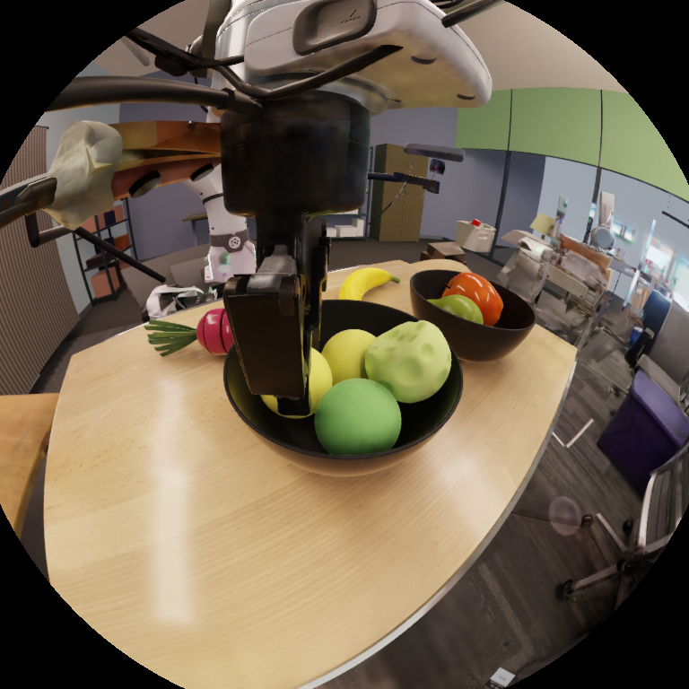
What's the as-the-crow-flies distance from the yellow banana at [353, 283] to the red onion at [182, 335]? Report lengths in meters. A rough figure will do. 0.24 meters
How far are the pale green ball at [411, 374] and the spot at pixel [261, 61] from each other? Report lengths in meters. A rough figure will do. 0.18 meters
What is the distance between the camera and the pale green ball at [411, 374]? Report lengths in meters. A rough figure will do. 0.17 meters
With the red onion at [182, 335] as zero, what's the depth of the yellow banana at [353, 283]? Report lengths in meters. A rough figure will do. 0.12 meters
Does the spot at pixel [433, 78] appear deeper in the image than the spot at pixel [227, 116]? No
Now find how far the spot at pixel [388, 429] is from the spot at pixel [167, 335]. Report lengths in meters. A rough figure will do. 0.24 meters
What distance is the spot at pixel [366, 446] from the camera at? Report lengths in meters. A rough figure will do. 0.15 meters
